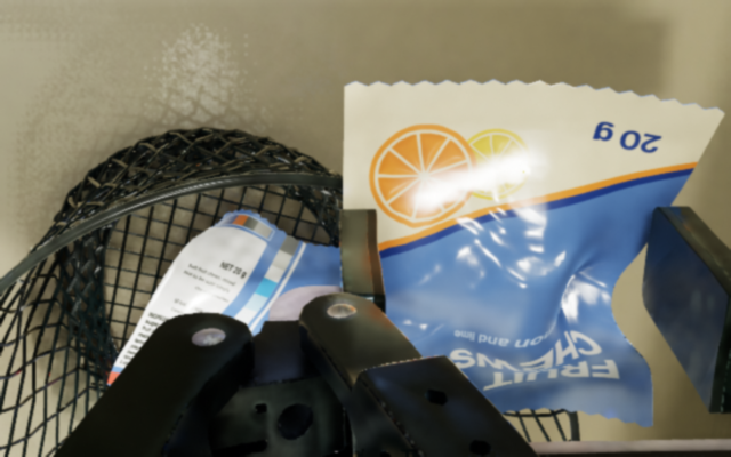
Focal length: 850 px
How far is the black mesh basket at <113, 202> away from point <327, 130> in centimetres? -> 11.0
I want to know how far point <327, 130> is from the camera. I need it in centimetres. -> 30.7
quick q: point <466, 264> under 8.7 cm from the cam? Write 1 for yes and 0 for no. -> 0
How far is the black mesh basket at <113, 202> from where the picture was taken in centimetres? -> 21.3
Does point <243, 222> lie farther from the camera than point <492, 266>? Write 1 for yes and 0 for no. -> 1
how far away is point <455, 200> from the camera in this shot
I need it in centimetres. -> 15.9
